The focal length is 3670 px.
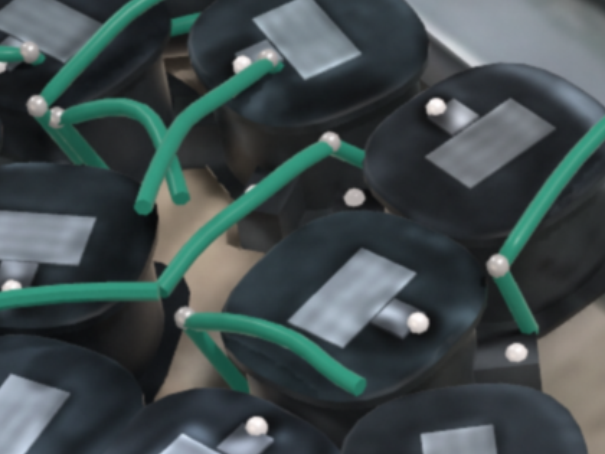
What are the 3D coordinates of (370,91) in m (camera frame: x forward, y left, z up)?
(0.524, -0.010, 0.019)

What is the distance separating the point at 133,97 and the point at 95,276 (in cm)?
4.5

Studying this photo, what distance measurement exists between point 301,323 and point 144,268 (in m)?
0.027

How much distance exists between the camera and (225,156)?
54.5 cm

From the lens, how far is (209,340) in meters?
0.498

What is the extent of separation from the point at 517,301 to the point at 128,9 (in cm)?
7.3

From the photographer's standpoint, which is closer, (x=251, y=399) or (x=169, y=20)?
(x=251, y=399)

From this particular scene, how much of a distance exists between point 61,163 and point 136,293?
44 mm

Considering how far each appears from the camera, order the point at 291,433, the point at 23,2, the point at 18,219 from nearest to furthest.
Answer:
the point at 291,433
the point at 18,219
the point at 23,2

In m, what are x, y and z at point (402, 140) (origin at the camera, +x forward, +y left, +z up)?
(0.516, -0.014, 0.012)

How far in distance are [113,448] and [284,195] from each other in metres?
0.064

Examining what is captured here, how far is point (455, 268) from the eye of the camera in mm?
496

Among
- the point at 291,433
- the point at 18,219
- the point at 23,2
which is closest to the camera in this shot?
the point at 291,433

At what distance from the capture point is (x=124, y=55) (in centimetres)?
53.7

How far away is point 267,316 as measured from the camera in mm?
494

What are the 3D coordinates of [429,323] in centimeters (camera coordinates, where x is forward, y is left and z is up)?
(48.9, -1.7, -1.3)

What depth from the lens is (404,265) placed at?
1.632 feet

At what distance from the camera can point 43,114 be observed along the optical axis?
0.522 metres

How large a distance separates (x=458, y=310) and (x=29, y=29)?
9.0 centimetres

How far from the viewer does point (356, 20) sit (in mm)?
536

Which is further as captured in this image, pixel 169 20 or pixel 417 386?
pixel 169 20

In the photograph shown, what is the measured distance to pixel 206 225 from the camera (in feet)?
1.615

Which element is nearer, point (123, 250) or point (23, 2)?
point (123, 250)
